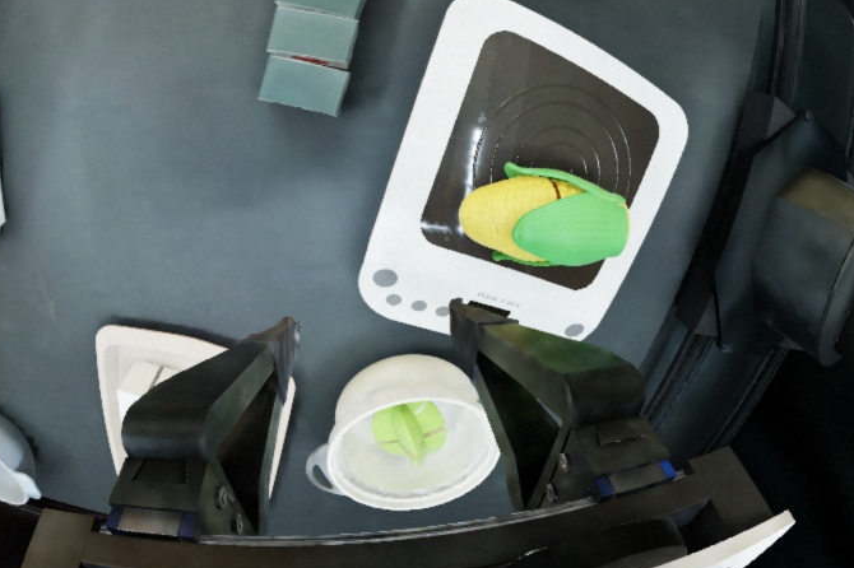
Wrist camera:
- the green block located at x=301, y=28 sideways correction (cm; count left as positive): +2.6
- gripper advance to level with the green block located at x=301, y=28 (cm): 6.6
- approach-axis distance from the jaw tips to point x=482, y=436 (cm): 4.7
